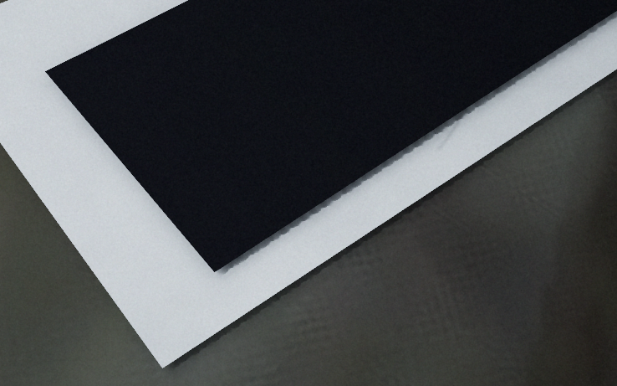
Which is closer to the camera if you compare the point at column 122, row 362 and the point at column 532, row 3?
Answer:
The point at column 122, row 362
Compute the depth of the point at column 117, row 127 in camera coordinates.
Answer:
About 7.9 inches
How far away from the viewer does the point at column 242, row 155 sit?
Answer:
About 7.9 inches
Say the depth of the point at column 610, row 12.
Answer:
About 9.3 inches
How far off is the point at column 150, row 278 from whoever took this picture?
Answer:
About 7.3 inches
What distance separates the point at column 229, row 249 from the camera?
Answer:
About 7.5 inches
how far the point at column 229, row 249 from the point at column 122, row 362
Answer:
About 1.1 inches
